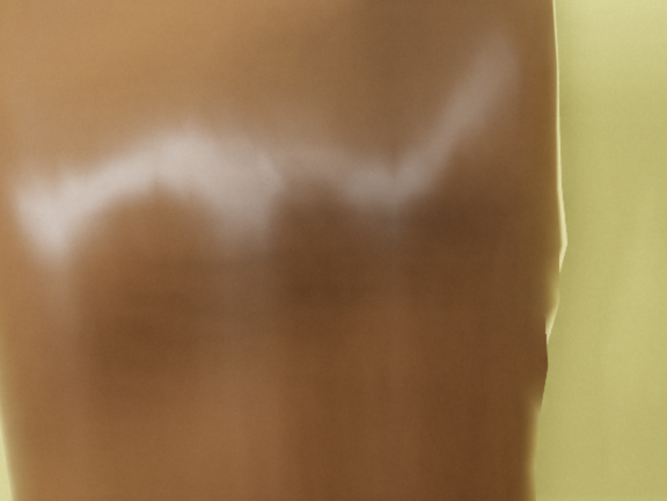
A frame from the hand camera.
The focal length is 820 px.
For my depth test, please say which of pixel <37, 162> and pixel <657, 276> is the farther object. Pixel <657, 276>.
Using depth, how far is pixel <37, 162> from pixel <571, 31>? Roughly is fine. 5 cm.
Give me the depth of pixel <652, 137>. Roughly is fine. 8 cm.
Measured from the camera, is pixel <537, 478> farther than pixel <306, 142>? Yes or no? Yes.
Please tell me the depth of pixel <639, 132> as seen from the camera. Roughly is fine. 8 cm.
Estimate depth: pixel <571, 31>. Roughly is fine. 8 cm.
